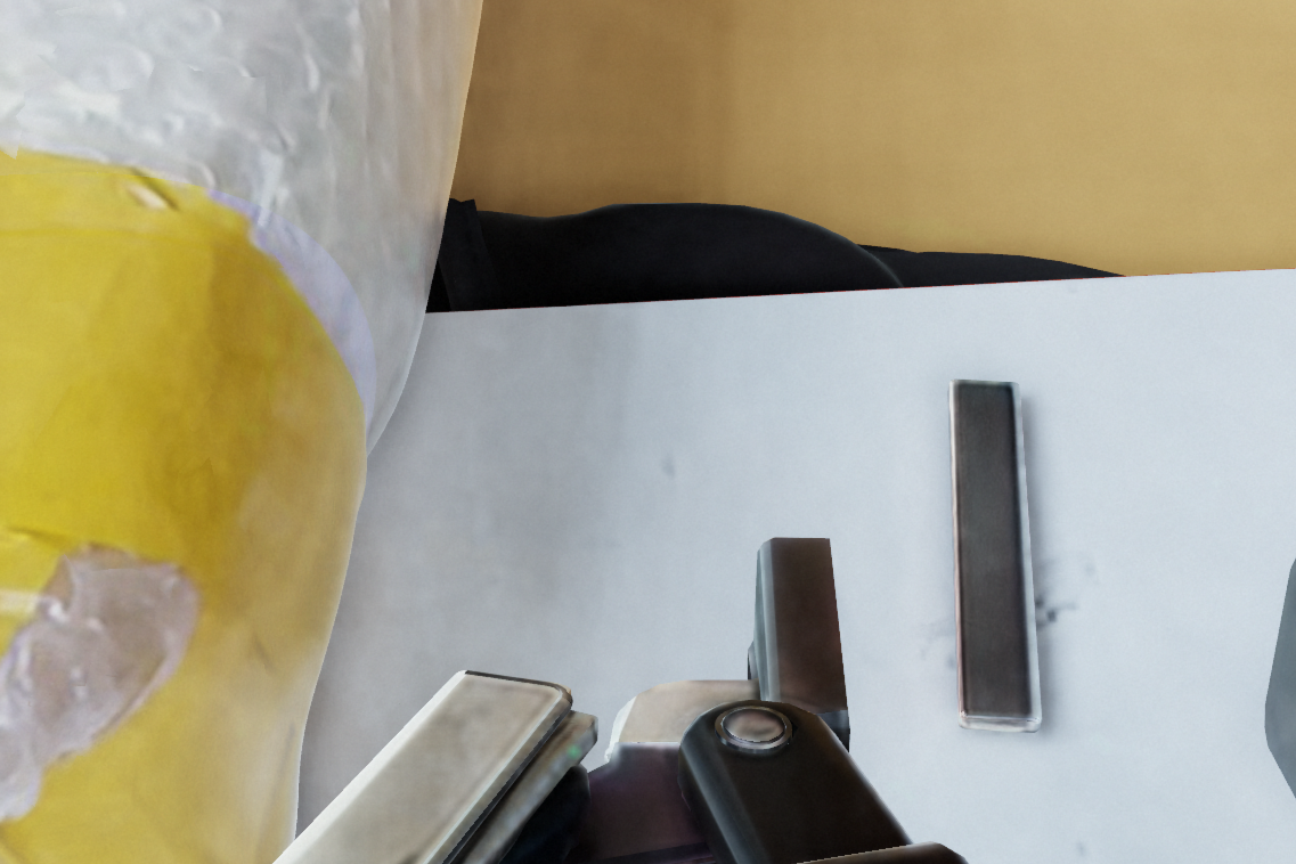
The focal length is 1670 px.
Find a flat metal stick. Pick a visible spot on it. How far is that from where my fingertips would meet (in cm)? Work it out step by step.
Where the fingertips would meet: pixel (1049, 617), depth ≈ 17.2 cm
Flat metal stick: pixel (1009, 702), depth ≈ 21.6 cm
Ahead = object depth − fingertip depth = 21.6 − 17.2 = 4.4 cm
Right of the fingertips ≈ 0.3 cm
Down from the fingertips ≈ 1.4 cm
Total distance = √(ahead² + right² + down²) = √(4.4² + 0.3² + 1.4²) = 4.6 cm
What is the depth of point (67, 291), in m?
0.183
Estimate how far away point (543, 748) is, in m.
0.117
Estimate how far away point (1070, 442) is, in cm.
24.7
